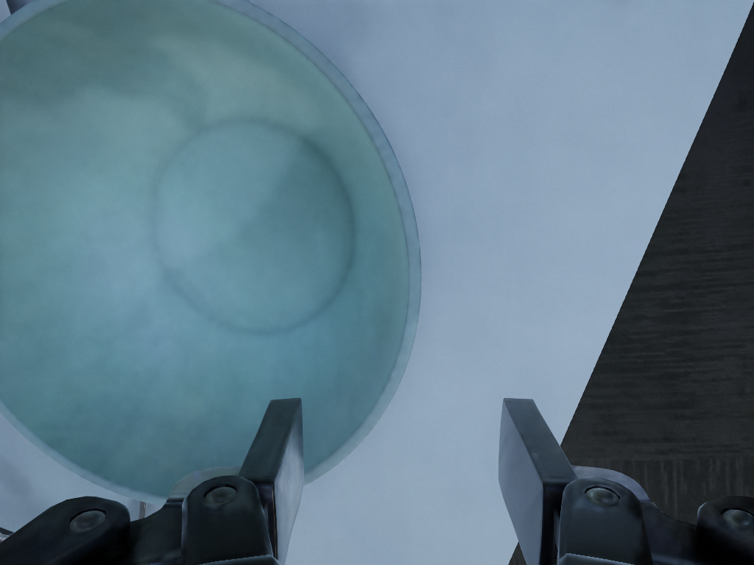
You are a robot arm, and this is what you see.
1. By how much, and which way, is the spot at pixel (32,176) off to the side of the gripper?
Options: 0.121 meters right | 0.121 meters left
0.121 meters left
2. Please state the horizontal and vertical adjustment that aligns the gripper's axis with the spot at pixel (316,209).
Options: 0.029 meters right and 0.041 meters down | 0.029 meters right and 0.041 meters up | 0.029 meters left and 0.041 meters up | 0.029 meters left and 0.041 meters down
0.029 meters left and 0.041 meters up
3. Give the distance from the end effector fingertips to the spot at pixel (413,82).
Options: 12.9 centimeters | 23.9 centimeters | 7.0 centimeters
12.9 centimeters
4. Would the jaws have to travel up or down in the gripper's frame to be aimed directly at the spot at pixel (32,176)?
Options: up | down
up
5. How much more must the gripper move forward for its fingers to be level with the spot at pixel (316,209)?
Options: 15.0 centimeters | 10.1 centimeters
10.1 centimeters
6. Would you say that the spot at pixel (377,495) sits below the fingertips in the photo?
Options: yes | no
yes
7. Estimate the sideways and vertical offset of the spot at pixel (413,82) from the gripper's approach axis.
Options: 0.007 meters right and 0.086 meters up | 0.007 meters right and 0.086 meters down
0.007 meters right and 0.086 meters up
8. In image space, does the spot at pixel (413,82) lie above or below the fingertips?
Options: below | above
above
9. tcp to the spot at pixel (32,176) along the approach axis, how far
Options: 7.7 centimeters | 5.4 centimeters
7.7 centimeters
